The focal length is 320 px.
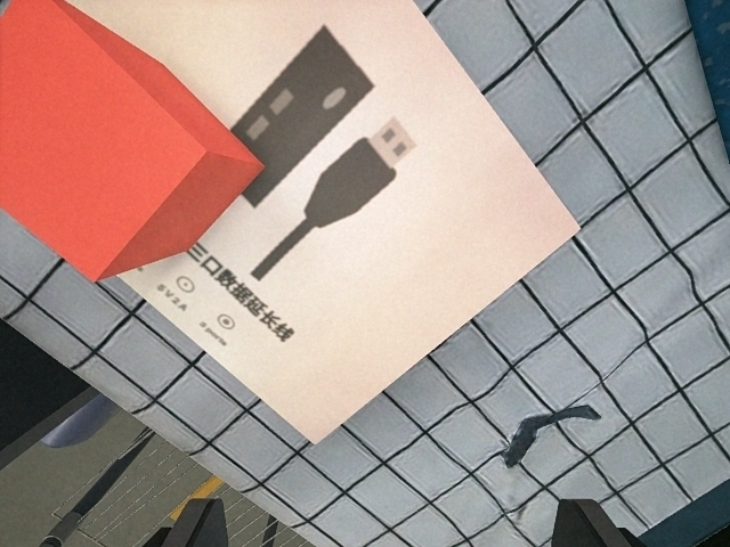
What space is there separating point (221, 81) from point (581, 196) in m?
0.19

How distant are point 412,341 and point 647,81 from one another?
182 millimetres

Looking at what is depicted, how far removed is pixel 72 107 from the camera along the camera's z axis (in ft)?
0.25

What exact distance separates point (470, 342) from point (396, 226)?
0.11m

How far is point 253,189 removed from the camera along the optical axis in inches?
5.06

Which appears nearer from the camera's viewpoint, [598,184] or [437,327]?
[437,327]

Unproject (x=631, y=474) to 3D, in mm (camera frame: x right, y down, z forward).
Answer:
(192, 145, 228)

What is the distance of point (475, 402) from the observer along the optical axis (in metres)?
0.21

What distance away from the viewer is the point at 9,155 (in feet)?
0.26

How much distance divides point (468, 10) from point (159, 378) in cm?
27.4

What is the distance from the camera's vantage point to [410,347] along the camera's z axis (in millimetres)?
147

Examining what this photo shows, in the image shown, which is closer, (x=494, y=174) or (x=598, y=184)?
(x=494, y=174)

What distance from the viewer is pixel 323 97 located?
0.395ft

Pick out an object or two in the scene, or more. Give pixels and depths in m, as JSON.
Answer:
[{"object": "wire rack", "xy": [80, 511], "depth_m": 0.450}]

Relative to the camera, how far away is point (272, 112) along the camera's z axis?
12.1cm

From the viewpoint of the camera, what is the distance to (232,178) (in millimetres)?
107

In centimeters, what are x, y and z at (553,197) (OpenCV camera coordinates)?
(7.8, -3.1, 13.1)

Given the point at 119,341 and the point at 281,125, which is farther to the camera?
the point at 119,341
